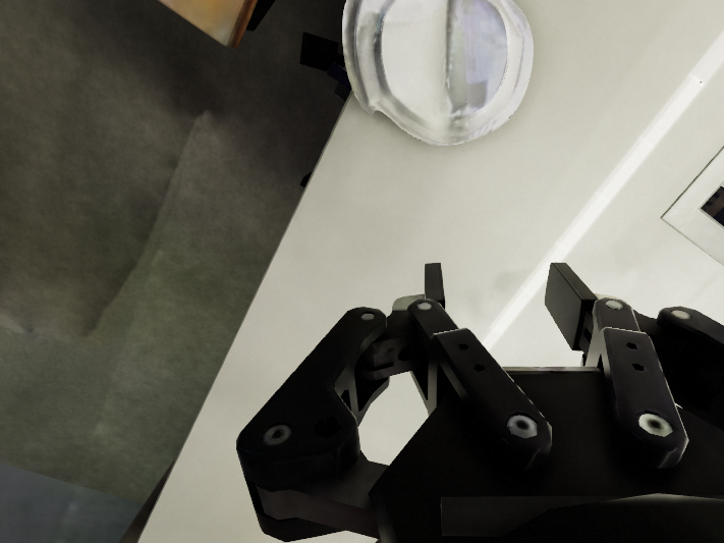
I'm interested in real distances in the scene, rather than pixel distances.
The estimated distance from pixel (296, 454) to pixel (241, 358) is 22.8 cm.
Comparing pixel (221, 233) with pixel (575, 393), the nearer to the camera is pixel (575, 393).
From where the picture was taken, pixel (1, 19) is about 104.2 cm away.
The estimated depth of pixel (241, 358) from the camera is 28.8 cm.
